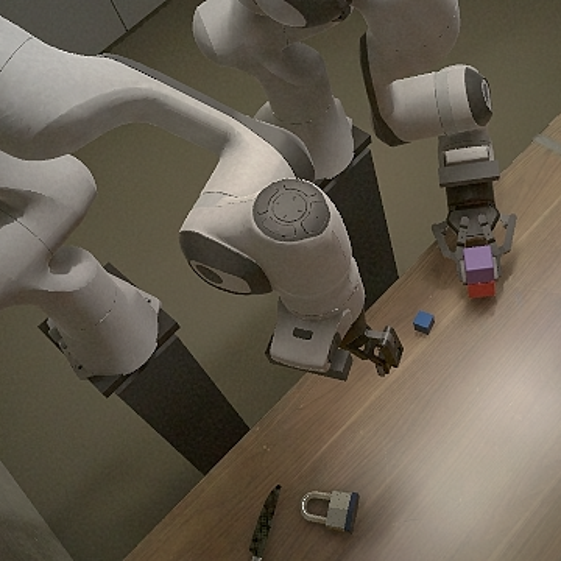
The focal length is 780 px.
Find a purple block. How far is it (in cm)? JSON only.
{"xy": [477, 259], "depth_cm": 116.7}
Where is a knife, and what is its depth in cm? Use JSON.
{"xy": [262, 532], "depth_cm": 112.5}
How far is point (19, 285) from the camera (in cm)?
102.7
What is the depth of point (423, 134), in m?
1.182
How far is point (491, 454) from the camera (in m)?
1.119
